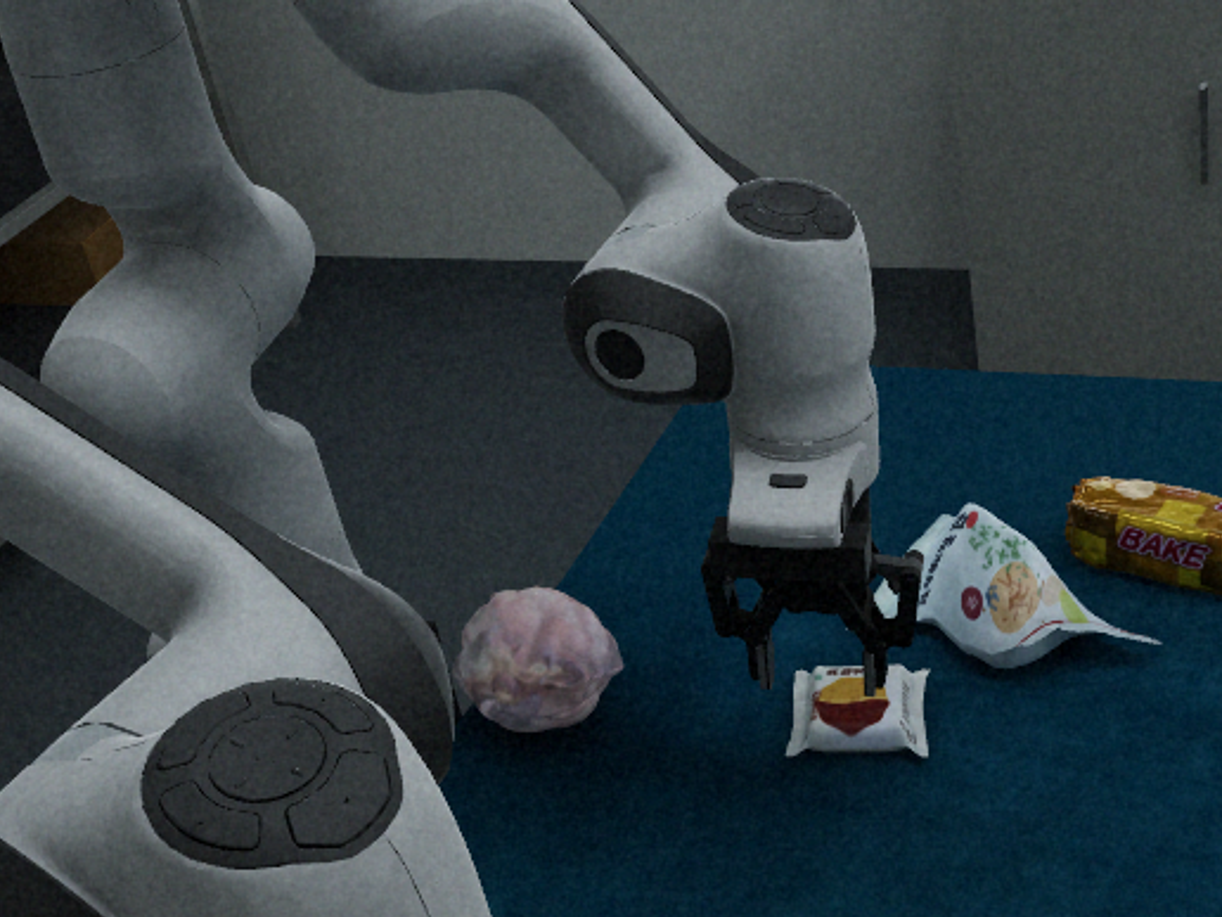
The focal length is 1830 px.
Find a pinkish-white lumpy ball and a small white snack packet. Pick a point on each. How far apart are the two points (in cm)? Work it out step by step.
Pinkish-white lumpy ball: pixel (552, 650), depth ≈ 129.7 cm
Small white snack packet: pixel (898, 719), depth ≈ 126.2 cm
Gap across the image ≈ 24.4 cm
Depth gap = 129.7 − 126.2 = 3.5 cm
Total distance = √(gap across the image² + depth gap²) = √(24.4² + 3.5²) = 24.6 cm
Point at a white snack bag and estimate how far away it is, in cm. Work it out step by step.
Location: (1012, 621)
Edges: (985, 661), (1053, 573)
Span in pixels = √((1053 − 985)² + (661 − 573)²) = 111 px
Real span ≈ 8.0 cm
Distance = focal length × real span / span in pixels = 1830 × 8.0 / 111 = 131.9 cm
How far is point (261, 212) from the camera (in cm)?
122.9
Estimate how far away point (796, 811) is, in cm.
123.7
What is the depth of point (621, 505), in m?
1.588
